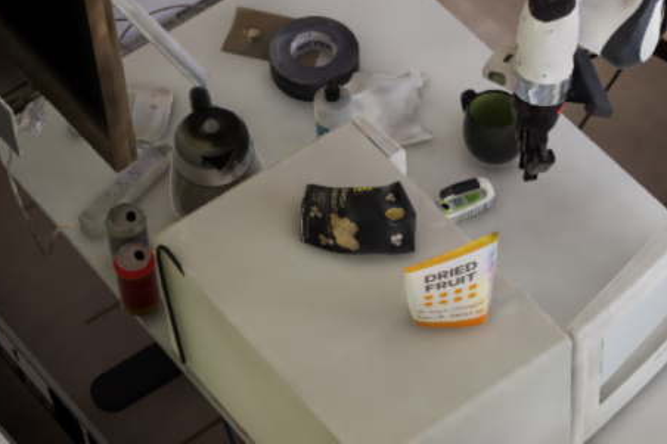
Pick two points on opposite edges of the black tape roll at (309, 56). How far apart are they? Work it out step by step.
Real size ≈ 15.9 cm
Endpoints: (271, 77), (354, 34)
Size in pixels = √((354 - 271)² + (77 - 34)²) = 93 px
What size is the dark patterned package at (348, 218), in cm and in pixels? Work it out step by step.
Real size ≈ 16.9 cm
Endpoints: (301, 218), (416, 218)
Size in pixels = 416 - 301 = 115 px
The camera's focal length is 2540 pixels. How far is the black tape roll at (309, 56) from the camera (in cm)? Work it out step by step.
Distance from the camera = focal length · real size / size in pixels = 2540 · 15.9 / 93 = 434.3 cm
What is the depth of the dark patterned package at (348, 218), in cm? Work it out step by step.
Distance from the camera = focal length · real size / size in pixels = 2540 · 16.9 / 115 = 373.3 cm
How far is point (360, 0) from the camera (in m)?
4.450
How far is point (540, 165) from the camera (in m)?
3.818
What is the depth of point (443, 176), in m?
4.190
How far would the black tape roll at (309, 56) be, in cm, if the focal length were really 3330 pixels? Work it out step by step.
Distance from the camera = focal length · real size / size in pixels = 3330 · 15.9 / 93 = 569.3 cm
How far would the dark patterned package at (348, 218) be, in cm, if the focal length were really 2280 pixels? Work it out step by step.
Distance from the camera = focal length · real size / size in pixels = 2280 · 16.9 / 115 = 335.1 cm
